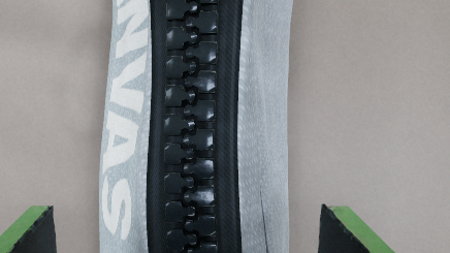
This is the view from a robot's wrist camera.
L/R of the spot at (56, 71) w.r.t. gripper - left
wrist-cam TCP alignment to the spot at (283, 123) - right: 3.9 cm, then up: 2.7 cm
Up or down in image to aim the fingers at the spot at (56, 71) - up
the spot at (420, 147) left or right of hand - right
